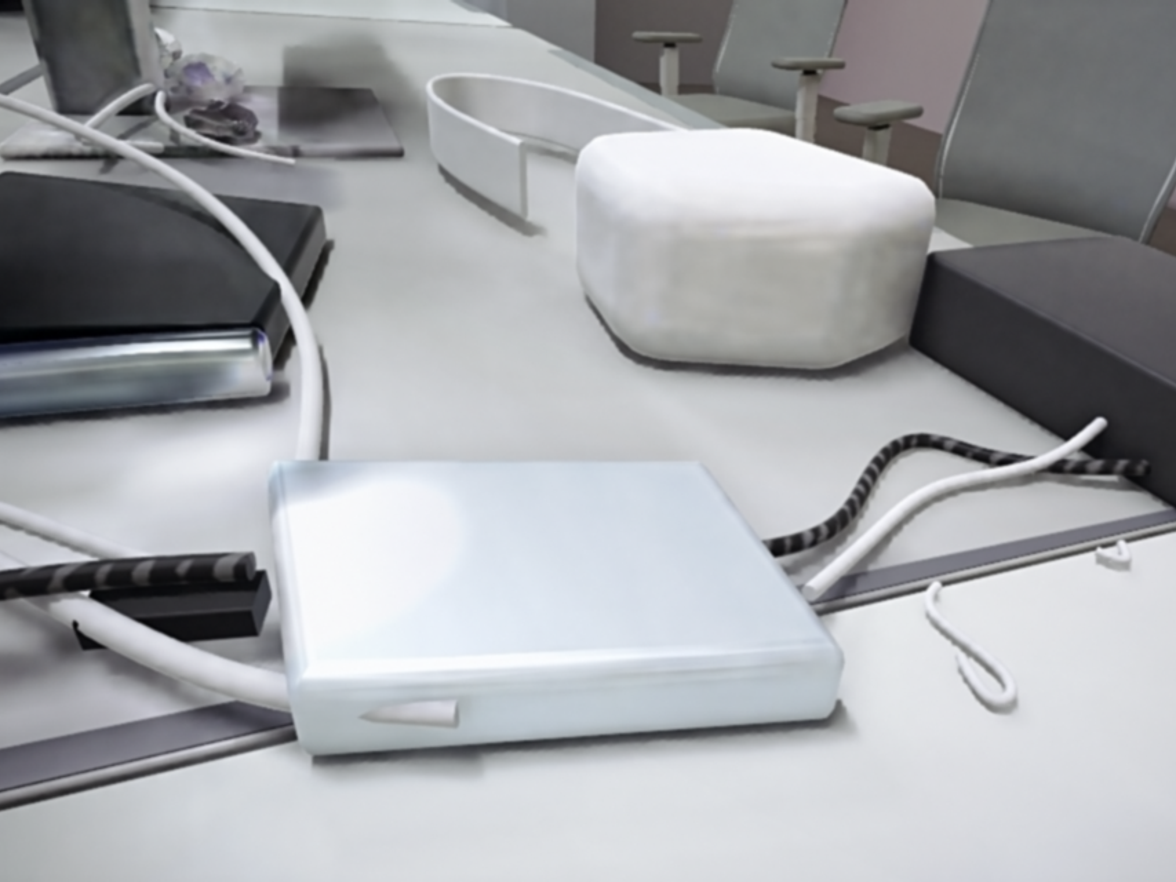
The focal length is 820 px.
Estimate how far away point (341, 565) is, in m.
0.17
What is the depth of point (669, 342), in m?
0.31
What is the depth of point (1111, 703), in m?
0.19
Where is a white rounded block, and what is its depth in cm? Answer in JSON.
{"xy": [756, 234], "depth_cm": 28.8}
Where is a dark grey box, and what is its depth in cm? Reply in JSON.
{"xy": [1082, 352], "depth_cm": 27.8}
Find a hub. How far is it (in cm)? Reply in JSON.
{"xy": [665, 637], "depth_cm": 16.1}
